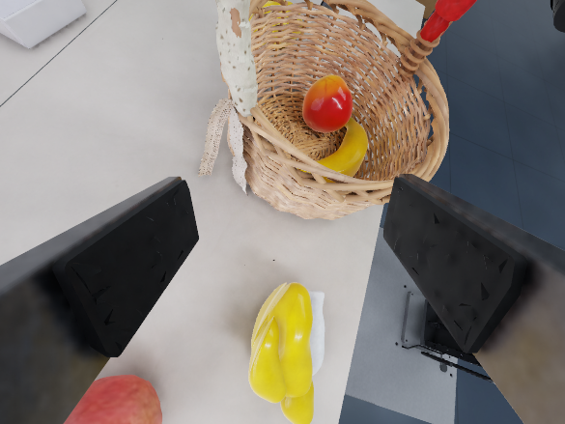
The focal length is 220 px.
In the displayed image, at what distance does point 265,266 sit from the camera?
8.81 inches

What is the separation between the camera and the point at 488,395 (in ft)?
3.419

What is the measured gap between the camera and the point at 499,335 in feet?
0.121

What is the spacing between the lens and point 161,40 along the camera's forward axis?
272mm

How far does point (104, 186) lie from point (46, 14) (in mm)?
192

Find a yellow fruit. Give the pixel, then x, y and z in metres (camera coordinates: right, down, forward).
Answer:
[287,353], at (0.004, 0.091, 0.142)

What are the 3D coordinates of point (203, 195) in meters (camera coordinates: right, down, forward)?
(-0.081, -0.017, 0.230)

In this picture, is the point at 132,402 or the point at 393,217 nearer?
the point at 393,217

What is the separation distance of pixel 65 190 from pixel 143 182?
62 mm

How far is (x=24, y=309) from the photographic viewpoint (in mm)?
32

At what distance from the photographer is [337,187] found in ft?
0.443

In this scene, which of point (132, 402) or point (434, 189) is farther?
point (132, 402)

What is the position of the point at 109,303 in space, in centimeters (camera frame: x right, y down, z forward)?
(-3.3, 1.7, 4.3)

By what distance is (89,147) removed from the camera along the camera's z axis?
221mm

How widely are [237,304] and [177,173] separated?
5.73 inches

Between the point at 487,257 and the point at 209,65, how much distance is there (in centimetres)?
33.4

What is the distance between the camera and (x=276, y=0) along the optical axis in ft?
0.588

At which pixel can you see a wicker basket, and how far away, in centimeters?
[294, 197], 17.6 centimeters

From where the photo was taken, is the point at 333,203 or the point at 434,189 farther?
the point at 333,203
